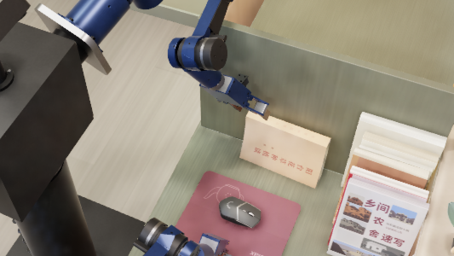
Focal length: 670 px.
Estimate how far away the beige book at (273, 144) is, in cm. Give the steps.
Real size: about 21.1 cm
Endpoints: (244, 134), (324, 163)
Apparent size = sqrt((324 - 244)^2 + (163 - 134)^2) = 85 px
Depth = focal length * real size / apparent size = 670 * 21.1 / 85 = 166.3 cm
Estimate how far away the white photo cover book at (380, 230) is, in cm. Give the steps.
Real size: about 16.4 cm
Endpoints: (338, 216), (413, 241)
Apparent size = sqrt((413 - 338)^2 + (241 - 216)^2) = 79 px
Depth = focal length * real size / apparent size = 670 * 16.4 / 79 = 139.1 cm
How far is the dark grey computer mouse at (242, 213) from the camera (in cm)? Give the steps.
Real size: about 10.6 cm
Endpoints: (219, 203), (259, 221)
Apparent size = sqrt((259 - 219)^2 + (221 - 203)^2) = 44 px
Depth = focal length * real size / apparent size = 670 * 10.6 / 44 = 161.4 cm
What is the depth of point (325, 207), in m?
1.627
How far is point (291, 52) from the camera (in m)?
1.435
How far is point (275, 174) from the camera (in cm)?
169.1
